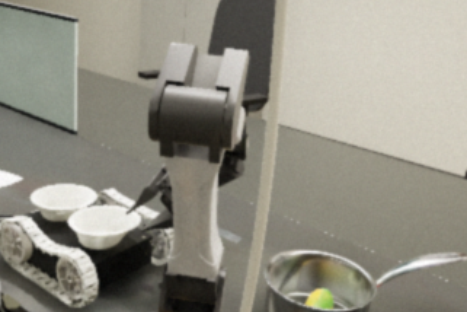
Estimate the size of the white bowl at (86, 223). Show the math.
Actual size ~ 10.3 cm
Edge pixels: (71, 227), (133, 227)
Size in the image = 133 - 71 = 62 px
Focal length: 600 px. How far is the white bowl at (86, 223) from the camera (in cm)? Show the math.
Depth = focal length * actual size / size in the image = 600 * 10.3 / 62 = 99.7 cm
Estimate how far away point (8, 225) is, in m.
1.055
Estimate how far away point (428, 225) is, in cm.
138.8
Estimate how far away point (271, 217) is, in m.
1.355
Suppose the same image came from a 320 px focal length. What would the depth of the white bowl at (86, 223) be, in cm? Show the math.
Depth = focal length * actual size / size in the image = 320 * 10.3 / 62 = 53.2 cm
